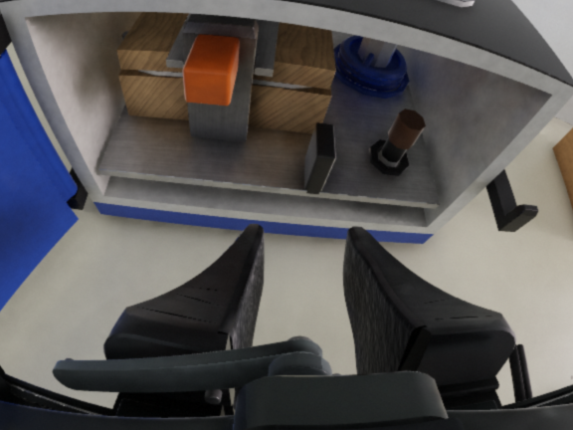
Do we move right or left to line up with the vial at <396, 148>? Horizontally, the vial at <396, 148> is offset from the gripper to the right.
Estimate the distance from the camera to the vial at <396, 148>. In camera coordinates, the vial at <396, 148> has a depth of 7.9in.
Current distance from fingertips to the grey bar at <214, 65>? From the end effector fingertips to the grey bar at <214, 65> it is 3.1in.
I want to know how far the point at <432, 104> is from the camera. Relative to the camera, the point at <432, 104> sits at a depth of 9.2in.
Which way to the point at <432, 104> from the tool tip, left or right? Relative to the end effector, the point at <432, 104> falls on the right.
Is the point at <286, 148> within a radius of 2in around the gripper fingertips? (Y/N) N
Find the gripper-frame vertical offset from the pointing axis to the vial at <396, 148>. To bring the jaws onto the vial at <396, 148> vertically in the wrist view, the gripper should travel 0.4in up.
Would the jaws have to travel up or down in the wrist-cam image to be aimed directly at the point at <432, 104>? In this camera frame, the fingers aim at the point at <432, 104> once they move up.
